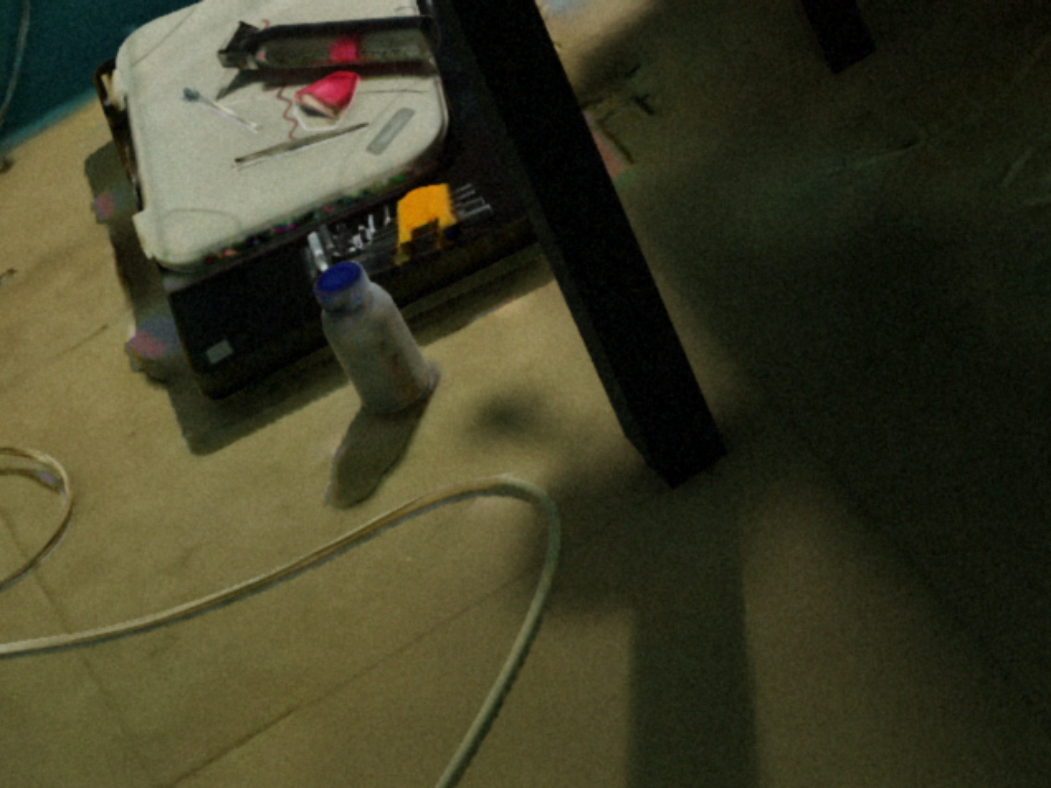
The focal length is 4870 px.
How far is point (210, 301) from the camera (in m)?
3.029
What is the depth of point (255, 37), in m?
3.119
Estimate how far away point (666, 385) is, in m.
2.737
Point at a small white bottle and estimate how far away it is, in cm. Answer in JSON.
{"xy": [367, 347], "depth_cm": 290.5}
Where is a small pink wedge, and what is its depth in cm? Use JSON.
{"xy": [332, 91], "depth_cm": 307.7}
